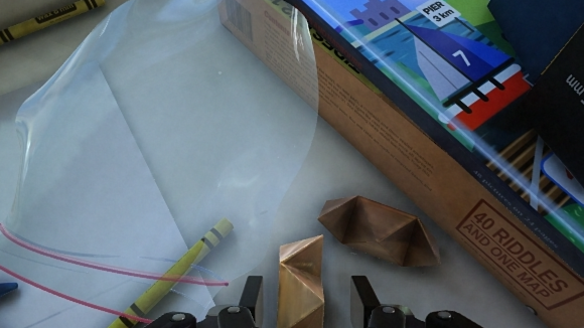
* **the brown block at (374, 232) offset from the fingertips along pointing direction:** 1.1 centimeters.
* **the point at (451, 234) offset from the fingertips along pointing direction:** 3.0 centimeters.
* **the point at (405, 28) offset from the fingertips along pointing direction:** 3.1 centimeters.
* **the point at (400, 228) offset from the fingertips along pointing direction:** 1.3 centimeters.
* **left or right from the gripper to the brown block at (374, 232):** Right.
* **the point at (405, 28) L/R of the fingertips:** Right.
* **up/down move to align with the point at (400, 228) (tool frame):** 3.0 centimeters up.
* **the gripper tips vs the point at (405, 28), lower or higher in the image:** Lower.
